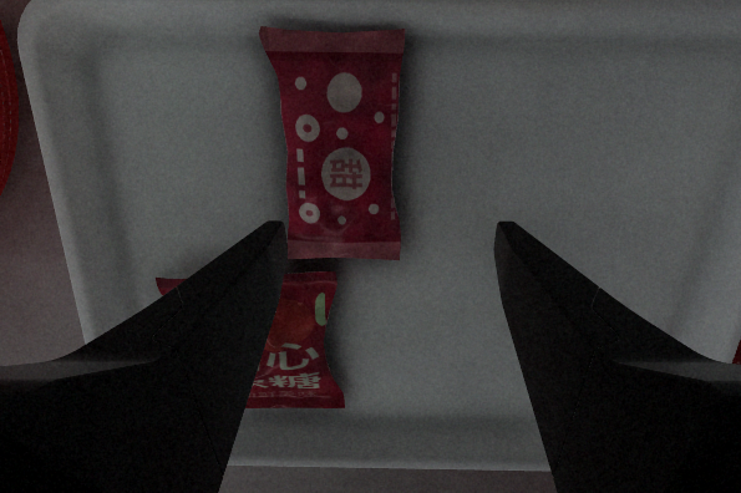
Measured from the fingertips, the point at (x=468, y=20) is 0.09 m away.
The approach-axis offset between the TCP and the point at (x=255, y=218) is 0.07 m.
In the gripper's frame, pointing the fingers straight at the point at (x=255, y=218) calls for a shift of 0.06 m to the left and 0.04 m down.
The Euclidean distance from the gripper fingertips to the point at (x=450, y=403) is 0.15 m.
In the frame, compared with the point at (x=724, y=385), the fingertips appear higher.
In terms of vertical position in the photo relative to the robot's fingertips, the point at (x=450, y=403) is further down.
